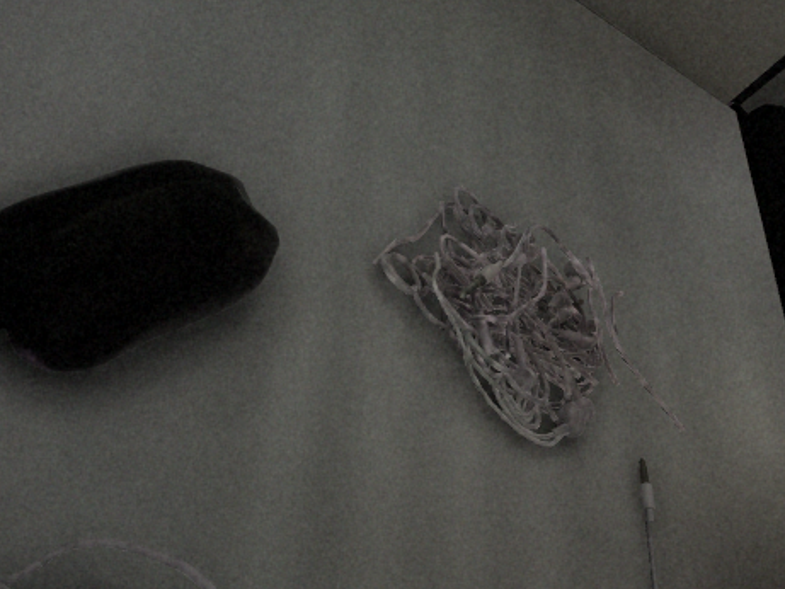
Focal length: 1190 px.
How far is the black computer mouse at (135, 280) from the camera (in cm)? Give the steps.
Real size ≈ 5.6 cm
Edge pixels: (103, 174), (154, 338)
Apparent size = √((154 - 103)² + (338 - 174)²) = 172 px
Depth = focal length × real size / apparent size = 1190 × 5.6 / 172 = 38.7 cm
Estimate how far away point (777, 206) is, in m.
1.43
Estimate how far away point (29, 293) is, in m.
0.36
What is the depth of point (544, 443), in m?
0.51
